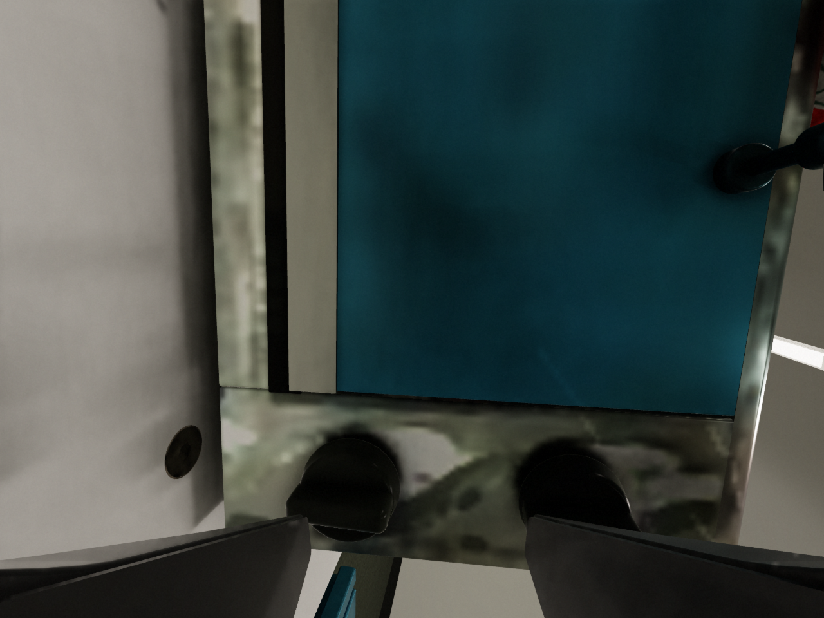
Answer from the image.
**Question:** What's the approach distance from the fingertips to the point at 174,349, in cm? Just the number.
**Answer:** 5.9

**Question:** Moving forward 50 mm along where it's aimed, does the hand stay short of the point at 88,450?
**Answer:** No.

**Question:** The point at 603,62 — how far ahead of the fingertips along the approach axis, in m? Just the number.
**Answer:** 0.064

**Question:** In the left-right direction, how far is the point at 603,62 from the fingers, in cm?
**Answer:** 5.7 right

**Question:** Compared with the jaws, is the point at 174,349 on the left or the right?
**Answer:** left

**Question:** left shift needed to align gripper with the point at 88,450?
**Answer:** Yes.

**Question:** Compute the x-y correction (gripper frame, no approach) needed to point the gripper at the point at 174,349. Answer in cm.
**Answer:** 8.9 left / 2.2 up

